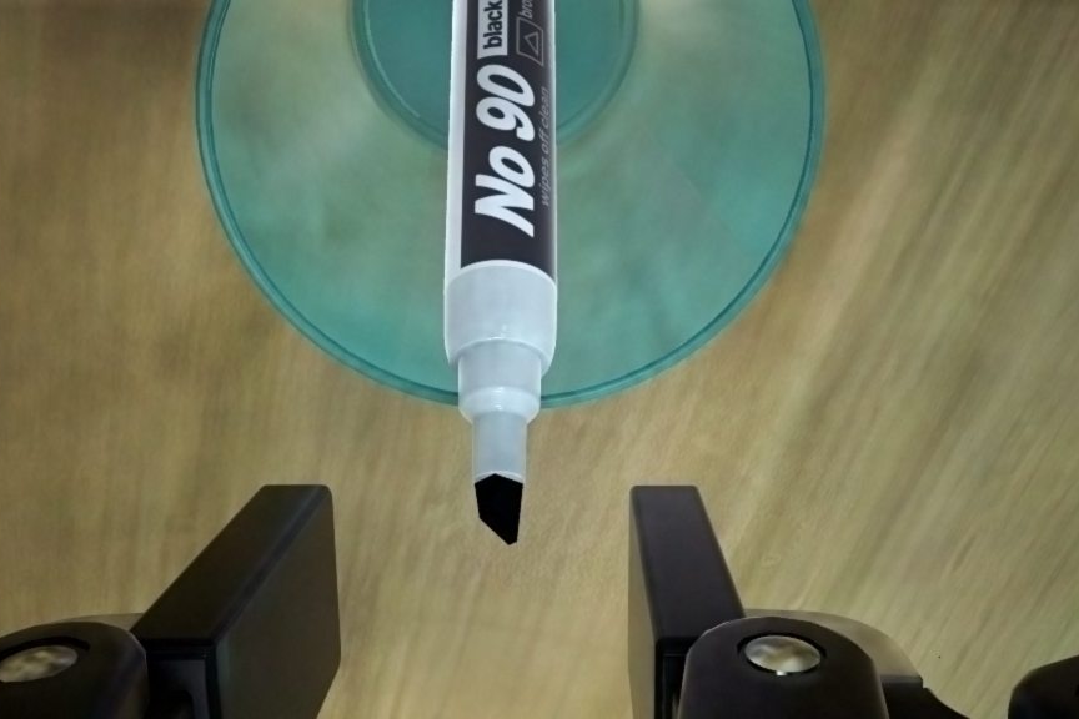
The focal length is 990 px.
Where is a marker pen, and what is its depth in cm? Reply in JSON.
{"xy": [488, 197], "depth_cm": 14.1}
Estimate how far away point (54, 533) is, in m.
0.244
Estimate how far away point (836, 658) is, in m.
0.060
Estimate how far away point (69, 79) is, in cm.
19.2
